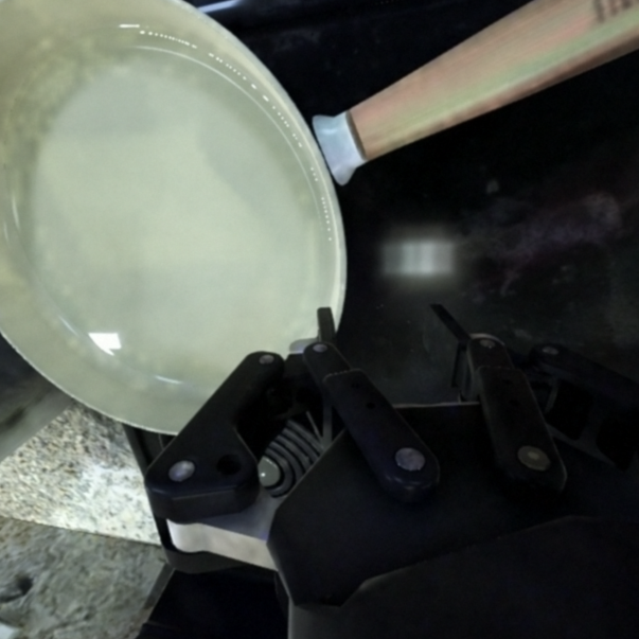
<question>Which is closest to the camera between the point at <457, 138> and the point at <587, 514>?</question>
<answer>point at <587, 514></answer>
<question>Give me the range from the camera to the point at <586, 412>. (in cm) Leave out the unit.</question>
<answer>11.9</answer>
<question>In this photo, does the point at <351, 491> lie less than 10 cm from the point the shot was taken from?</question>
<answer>yep</answer>
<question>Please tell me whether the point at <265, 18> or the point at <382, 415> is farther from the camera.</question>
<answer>point at <265, 18></answer>
